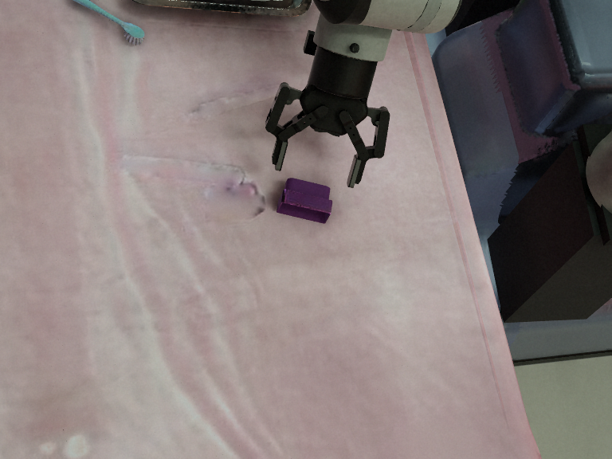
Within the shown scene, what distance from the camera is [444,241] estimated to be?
1.682m

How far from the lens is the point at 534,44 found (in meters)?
1.905

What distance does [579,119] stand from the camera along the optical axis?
1896 millimetres

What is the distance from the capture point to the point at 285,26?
176.2 centimetres

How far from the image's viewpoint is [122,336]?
5.025ft

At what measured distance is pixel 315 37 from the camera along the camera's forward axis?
5.118 ft

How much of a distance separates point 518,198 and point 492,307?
44.8 centimetres

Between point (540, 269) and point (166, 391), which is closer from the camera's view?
point (166, 391)

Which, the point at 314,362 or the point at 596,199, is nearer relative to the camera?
the point at 314,362

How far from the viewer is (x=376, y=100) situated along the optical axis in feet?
5.731

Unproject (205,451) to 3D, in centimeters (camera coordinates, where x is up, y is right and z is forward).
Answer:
(-25.1, -11.3, 149.8)

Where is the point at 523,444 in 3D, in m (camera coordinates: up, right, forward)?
(-0.260, 0.263, 1.603)

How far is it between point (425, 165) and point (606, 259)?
309 mm

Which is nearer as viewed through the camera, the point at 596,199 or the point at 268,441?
the point at 268,441

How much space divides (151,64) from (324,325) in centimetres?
40.5

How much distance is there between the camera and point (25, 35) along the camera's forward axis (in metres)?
1.666

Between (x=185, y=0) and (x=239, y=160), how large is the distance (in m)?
0.240
